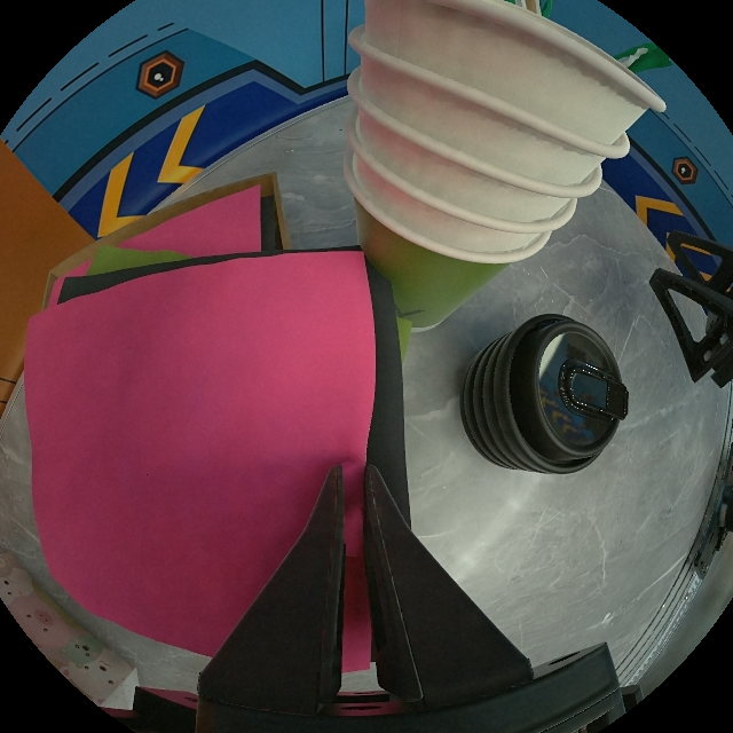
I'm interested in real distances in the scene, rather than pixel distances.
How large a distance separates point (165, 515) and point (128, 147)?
0.977 feet

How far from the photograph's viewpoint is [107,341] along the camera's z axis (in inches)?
4.10

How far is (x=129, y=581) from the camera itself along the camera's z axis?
0.258 ft

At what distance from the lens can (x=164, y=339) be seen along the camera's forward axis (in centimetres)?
10.7

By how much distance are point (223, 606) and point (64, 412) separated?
120 millimetres

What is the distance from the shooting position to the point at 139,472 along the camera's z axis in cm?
9.6

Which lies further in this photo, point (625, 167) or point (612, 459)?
point (625, 167)

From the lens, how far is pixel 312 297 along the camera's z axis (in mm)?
117

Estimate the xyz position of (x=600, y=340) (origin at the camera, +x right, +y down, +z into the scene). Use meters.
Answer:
(0.131, -0.014, 0.131)

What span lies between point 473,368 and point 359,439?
10.0 centimetres

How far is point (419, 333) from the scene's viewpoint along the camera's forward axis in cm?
19.2

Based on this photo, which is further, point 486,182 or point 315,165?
point 315,165

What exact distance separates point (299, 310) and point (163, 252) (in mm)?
89

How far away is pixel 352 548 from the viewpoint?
8.4cm

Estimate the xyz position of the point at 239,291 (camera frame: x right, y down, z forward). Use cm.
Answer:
(-5.3, -3.1, 11.4)

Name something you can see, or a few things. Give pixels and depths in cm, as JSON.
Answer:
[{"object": "black lid", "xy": [494, 446], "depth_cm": 15.1}]

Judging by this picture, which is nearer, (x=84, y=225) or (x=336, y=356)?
(x=336, y=356)

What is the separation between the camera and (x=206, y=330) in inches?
4.30
